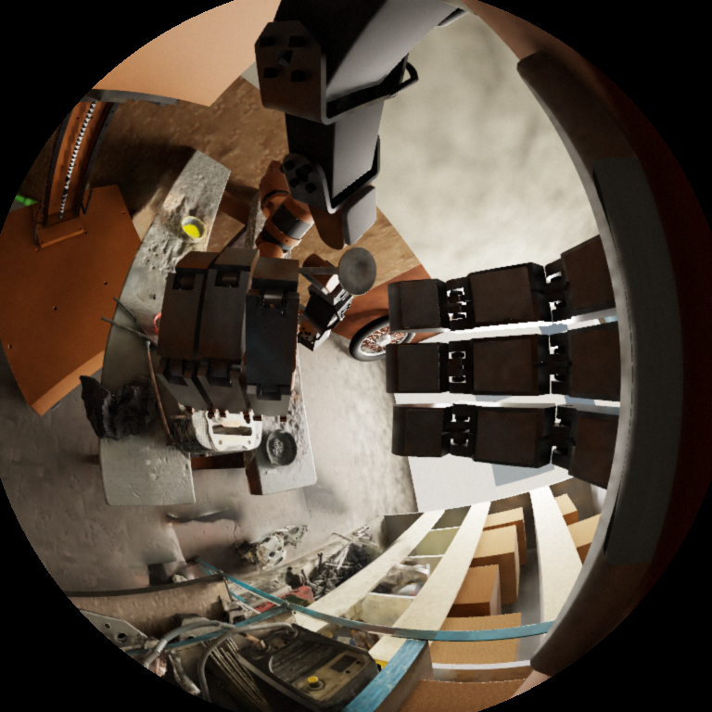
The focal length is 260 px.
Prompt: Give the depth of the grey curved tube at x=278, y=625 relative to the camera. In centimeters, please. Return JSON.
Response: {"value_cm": 29.7}

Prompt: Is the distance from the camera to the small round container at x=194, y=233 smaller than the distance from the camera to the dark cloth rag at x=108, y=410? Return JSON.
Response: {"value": false}

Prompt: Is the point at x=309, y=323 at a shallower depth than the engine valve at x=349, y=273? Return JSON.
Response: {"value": false}

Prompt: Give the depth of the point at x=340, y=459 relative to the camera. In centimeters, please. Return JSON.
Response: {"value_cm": 162.5}

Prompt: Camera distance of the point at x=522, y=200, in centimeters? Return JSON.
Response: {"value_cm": 102.4}

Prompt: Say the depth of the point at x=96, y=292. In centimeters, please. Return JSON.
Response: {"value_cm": 46.6}

